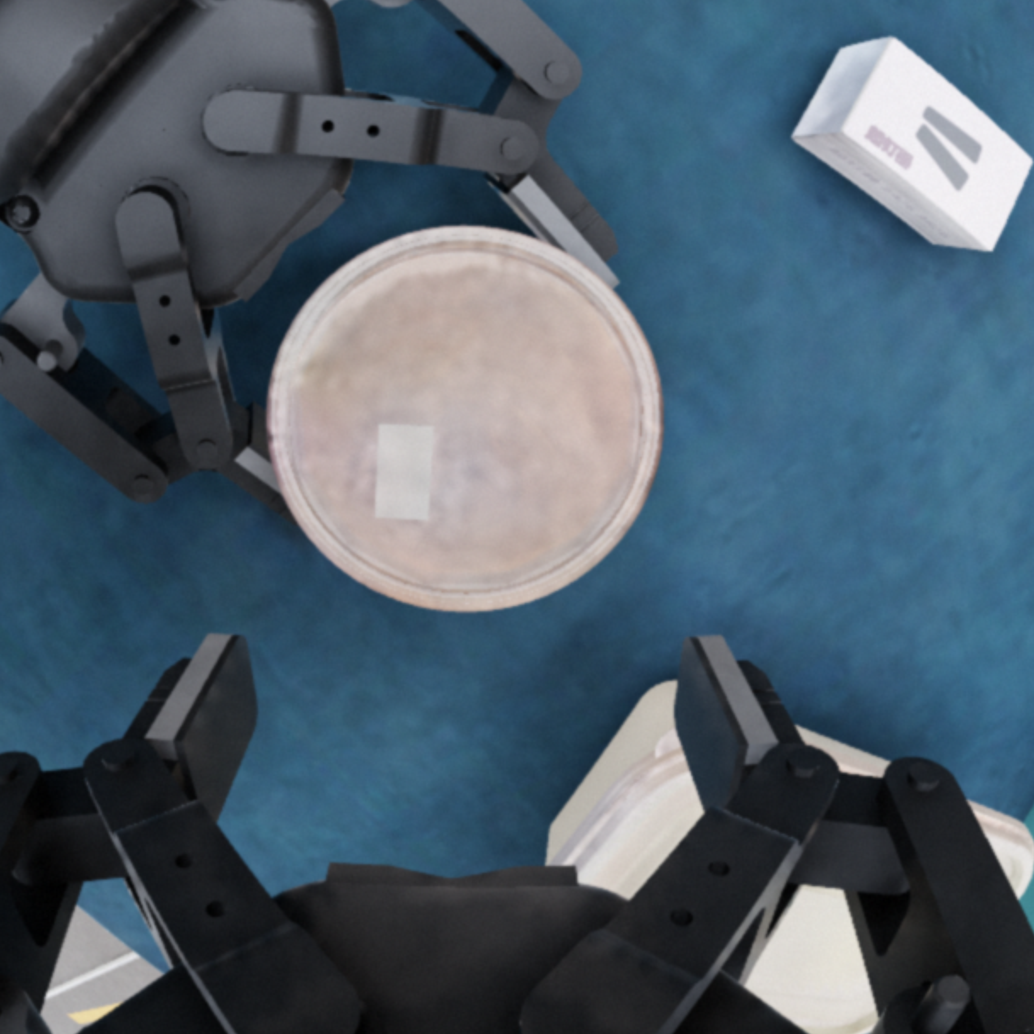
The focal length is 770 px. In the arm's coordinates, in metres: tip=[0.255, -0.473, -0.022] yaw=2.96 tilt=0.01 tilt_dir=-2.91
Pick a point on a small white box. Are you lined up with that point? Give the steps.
Small white box: at (948, 187)
Spot straight below the gripper: (466, 605)
Gap right in the image ≈ 0.130 m
Gap up in the image ≈ 0.105 m
Image right, in the arm's axes = (cos(yaw), sin(yaw)) = (cos(2.96), sin(2.96)) = (-0.984, 0.181)
Image up, in the arm's axes = (-sin(yaw), cos(yaw)) = (-0.181, -0.984)
Move = gap right · image right + gap up · image up = 0.130 · (-0.984, 0.181) + 0.105 · (-0.181, -0.984) = (-0.147, -0.080) m
Target = tip + move = (0.255, -0.473) + (-0.147, -0.080) = (0.108, -0.553) m
Length of the move = √((-0.147)² + (-0.080)²) = 0.167 m
Lined up (within 0.02 m)? 0.167 ≥ 0.02, so no
